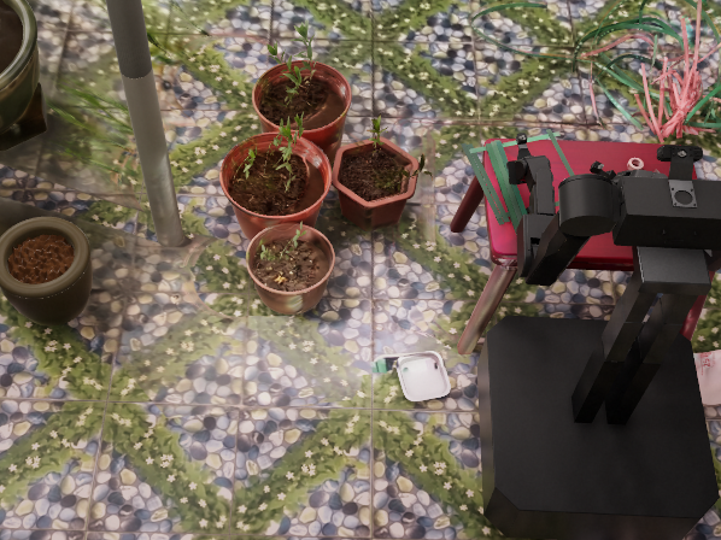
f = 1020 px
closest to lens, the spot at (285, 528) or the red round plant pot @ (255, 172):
the spot at (285, 528)
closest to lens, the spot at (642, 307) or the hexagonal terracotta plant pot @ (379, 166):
the spot at (642, 307)
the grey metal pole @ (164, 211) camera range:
3.3 m
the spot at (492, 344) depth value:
3.0 m
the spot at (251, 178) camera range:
3.4 m
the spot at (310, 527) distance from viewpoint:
2.9 m
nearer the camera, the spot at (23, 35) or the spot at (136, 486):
the spot at (136, 486)
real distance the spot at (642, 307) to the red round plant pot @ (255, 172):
1.5 m
